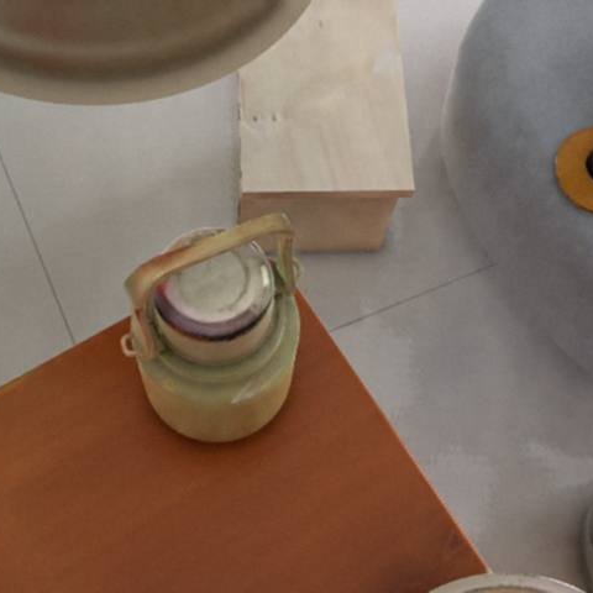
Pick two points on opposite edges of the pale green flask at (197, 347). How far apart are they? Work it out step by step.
Actual span ≈ 10.3 cm
Endpoints: (139, 369), (297, 310)
Span in the image = √((297 − 139)² + (369 − 310)²) = 169 px
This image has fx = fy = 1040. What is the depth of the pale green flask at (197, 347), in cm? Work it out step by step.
Distance = focal length × actual span / span in the image = 1040 × 10.3 / 169 = 63.4 cm
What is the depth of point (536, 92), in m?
1.073
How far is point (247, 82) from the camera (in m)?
1.092
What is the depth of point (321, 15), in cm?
113.2
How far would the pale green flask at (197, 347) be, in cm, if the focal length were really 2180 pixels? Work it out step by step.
Distance = focal length × actual span / span in the image = 2180 × 10.3 / 169 = 132.9 cm
